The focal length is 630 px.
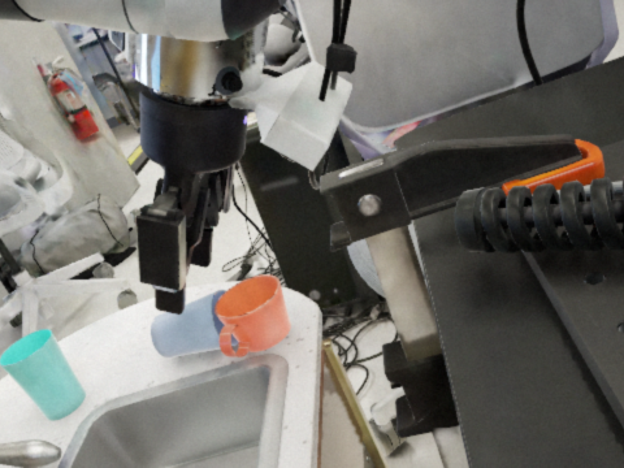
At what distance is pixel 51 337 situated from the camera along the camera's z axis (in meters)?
0.521

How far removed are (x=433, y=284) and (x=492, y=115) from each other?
17.1 centimetres

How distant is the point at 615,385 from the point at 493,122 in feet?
0.772

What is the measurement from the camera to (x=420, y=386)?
287 millimetres

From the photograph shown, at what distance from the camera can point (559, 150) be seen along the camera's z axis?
24.2 centimetres

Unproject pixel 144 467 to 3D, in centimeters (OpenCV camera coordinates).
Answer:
(-14.2, 19.8, 53.3)

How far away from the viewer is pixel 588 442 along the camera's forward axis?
15.7cm

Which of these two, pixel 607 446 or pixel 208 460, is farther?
pixel 208 460

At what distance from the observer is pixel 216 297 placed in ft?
1.769

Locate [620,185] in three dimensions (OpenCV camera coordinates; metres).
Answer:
(0.107, -0.017, 0.223)

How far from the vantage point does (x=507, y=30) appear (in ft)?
3.227

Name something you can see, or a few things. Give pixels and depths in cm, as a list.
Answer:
- teal cup (24, 356): 54.2 cm
- tap lever (40, 456): 44.6 cm
- red cup (252, 324): 48.9 cm

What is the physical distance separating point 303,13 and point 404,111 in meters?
0.225

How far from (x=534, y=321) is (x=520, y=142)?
2.92 inches

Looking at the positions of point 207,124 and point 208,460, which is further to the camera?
point 208,460

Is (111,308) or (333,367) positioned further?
(111,308)

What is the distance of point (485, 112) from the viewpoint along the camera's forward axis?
15.10 inches

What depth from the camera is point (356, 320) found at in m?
1.459
